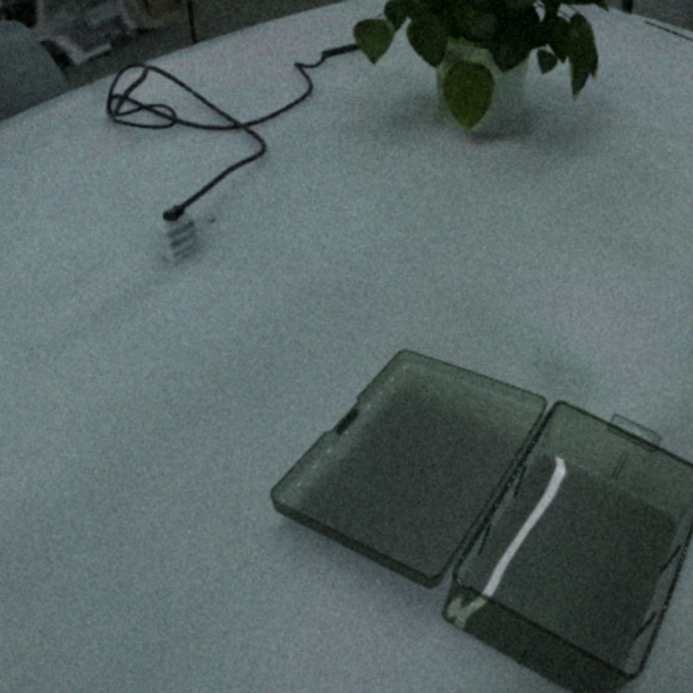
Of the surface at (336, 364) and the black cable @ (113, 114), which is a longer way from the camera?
The black cable @ (113, 114)
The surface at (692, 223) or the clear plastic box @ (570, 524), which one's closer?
The clear plastic box @ (570, 524)
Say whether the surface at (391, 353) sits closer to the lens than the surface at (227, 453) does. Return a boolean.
False
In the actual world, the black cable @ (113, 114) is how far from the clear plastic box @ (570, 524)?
81.9 cm
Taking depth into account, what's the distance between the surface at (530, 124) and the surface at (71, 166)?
65.7 cm
